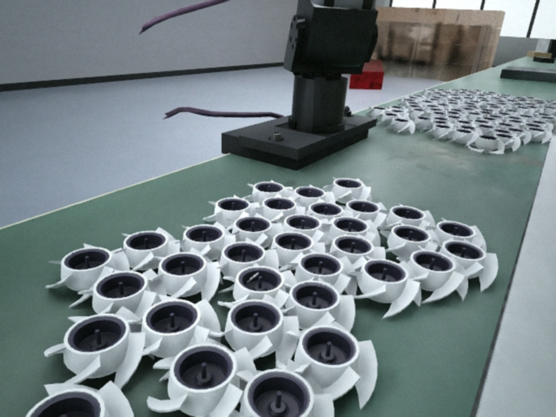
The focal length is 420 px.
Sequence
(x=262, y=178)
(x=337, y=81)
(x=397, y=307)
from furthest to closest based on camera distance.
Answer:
1. (x=337, y=81)
2. (x=262, y=178)
3. (x=397, y=307)

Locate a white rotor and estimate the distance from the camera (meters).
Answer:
(210,373), 0.168 meters

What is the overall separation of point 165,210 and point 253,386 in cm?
19.9

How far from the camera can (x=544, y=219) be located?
0.351 meters

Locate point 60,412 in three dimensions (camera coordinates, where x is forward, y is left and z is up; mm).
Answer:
(146, 76, -71)

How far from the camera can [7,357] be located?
0.596 feet

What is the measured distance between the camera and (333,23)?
410mm

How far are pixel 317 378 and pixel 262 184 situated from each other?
0.659 feet

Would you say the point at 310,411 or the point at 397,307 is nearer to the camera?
the point at 310,411

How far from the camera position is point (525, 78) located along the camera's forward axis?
4.666ft

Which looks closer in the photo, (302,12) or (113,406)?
(113,406)

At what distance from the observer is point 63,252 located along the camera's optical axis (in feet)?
0.861

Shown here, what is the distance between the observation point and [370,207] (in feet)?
1.049

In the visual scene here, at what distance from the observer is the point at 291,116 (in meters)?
0.503

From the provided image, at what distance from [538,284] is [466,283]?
0.174ft

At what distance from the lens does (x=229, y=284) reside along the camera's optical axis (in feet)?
0.789

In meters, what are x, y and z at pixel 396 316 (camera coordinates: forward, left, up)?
(0.222, -0.063, -0.057)

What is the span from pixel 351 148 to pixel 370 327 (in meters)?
0.336
